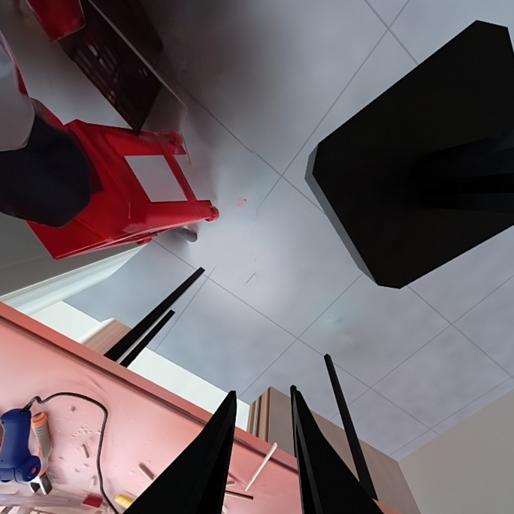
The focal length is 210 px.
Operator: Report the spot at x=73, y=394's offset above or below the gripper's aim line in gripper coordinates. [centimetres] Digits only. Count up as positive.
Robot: -14.6
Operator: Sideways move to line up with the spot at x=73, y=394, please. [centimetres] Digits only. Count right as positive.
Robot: -27.2
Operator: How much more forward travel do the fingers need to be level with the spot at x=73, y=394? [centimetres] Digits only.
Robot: 12.5
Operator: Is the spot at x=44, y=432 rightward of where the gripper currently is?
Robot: No
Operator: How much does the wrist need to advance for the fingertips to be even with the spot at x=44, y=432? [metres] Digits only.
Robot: 0.125
